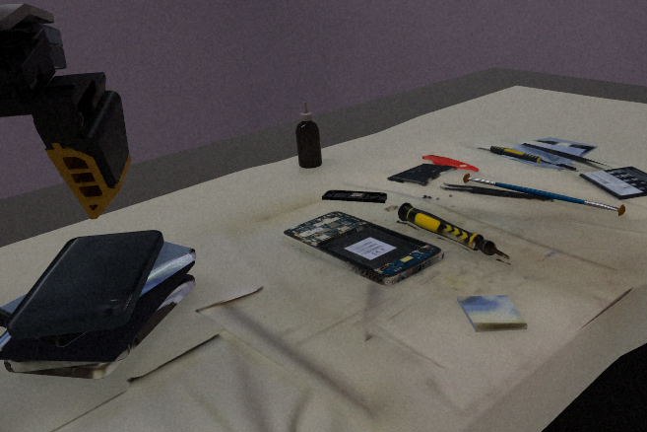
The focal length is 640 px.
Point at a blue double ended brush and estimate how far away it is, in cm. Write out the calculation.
Pixel: (515, 187)
Endpoints: (464, 178), (625, 210)
Size in pixels = sqrt((625 - 464)**2 + (210 - 178)**2) = 164 px
Real size ~ 17.1 cm
Depth = focal length * real size / size in pixels = 640 * 17.1 / 164 = 66.7 cm
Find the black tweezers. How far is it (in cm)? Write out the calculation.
Pixel: (472, 190)
Endpoints: (440, 186), (554, 199)
Size in pixels = sqrt((554 - 440)**2 + (199 - 186)**2) = 115 px
Real size ~ 11.8 cm
Depth = focal length * real size / size in pixels = 640 * 11.8 / 115 = 65.7 cm
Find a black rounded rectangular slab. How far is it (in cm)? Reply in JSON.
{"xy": [99, 287], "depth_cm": 42.2}
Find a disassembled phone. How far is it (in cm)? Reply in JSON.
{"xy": [346, 241], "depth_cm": 56.5}
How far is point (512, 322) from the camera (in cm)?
44.1
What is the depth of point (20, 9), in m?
0.35
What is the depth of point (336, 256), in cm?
53.2
